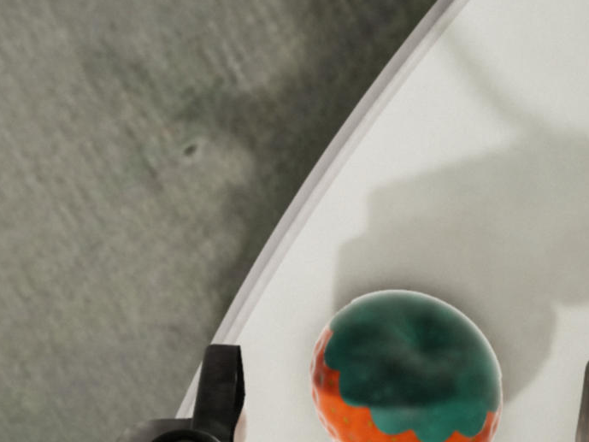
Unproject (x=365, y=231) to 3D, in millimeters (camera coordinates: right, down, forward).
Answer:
(17, 2, 197)

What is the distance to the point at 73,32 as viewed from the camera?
0.896 m

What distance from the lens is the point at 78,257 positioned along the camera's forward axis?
0.959 metres

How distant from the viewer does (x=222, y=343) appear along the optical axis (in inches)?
8.03

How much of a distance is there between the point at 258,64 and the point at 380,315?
0.766 meters

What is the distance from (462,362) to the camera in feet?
0.560

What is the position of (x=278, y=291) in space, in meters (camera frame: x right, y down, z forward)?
(-0.004, 0.017, 0.200)

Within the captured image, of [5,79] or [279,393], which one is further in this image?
[5,79]

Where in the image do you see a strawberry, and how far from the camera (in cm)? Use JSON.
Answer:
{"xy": [418, 413], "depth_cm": 16.4}

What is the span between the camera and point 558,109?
0.629 feet

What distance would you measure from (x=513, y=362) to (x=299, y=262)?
0.197 ft

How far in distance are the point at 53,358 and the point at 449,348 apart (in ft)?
2.934

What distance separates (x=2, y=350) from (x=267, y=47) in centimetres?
49.9

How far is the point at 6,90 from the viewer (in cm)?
90.9

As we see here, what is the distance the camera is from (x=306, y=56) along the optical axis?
0.911 meters

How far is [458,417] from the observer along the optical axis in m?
0.165

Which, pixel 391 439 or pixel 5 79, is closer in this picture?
pixel 391 439
